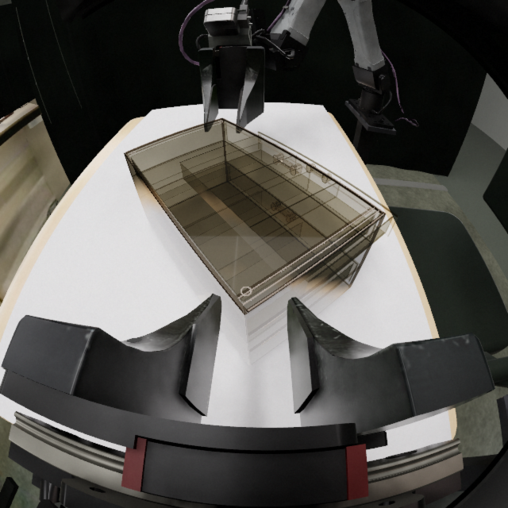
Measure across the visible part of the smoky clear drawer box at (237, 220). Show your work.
Actual size ≈ 15.9 cm
Edges: (177, 266), (316, 162)
Size in pixels = √((316 − 177)² + (266 − 162)²) = 174 px
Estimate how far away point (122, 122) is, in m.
1.493
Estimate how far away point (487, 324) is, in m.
0.438
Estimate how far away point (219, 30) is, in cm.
24.6
